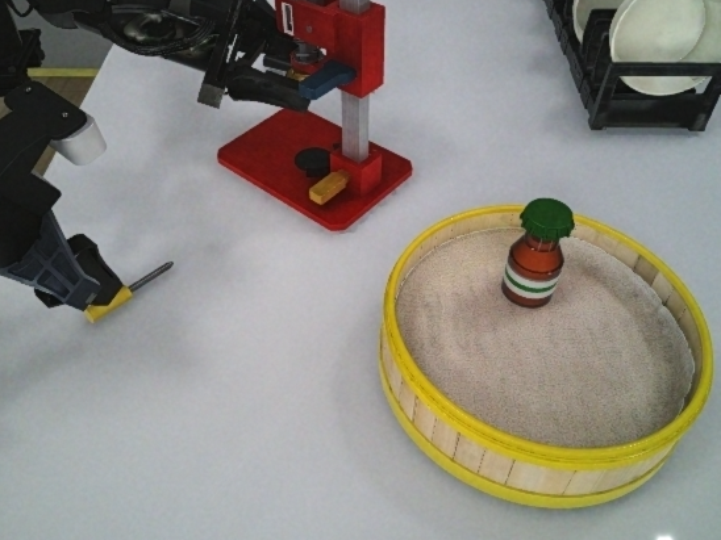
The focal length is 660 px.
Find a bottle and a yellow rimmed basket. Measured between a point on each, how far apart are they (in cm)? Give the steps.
Bottle: at (537, 284), depth ≈ 46.9 cm
Yellow rimmed basket: at (586, 472), depth ≈ 38.4 cm
Difference in the image plane ≈ 10.2 cm
Depth difference = 46.9 - 38.4 = 8.5 cm
Distance = √(difference in the image plane² + depth difference²) = √(10.2² + 8.5²) = 13.3 cm
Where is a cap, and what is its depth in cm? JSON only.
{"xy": [534, 218], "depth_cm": 44.2}
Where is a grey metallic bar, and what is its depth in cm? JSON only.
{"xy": [353, 125], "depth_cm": 58.1}
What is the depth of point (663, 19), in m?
0.666
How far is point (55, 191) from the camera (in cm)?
43.0
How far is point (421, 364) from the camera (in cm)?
46.1
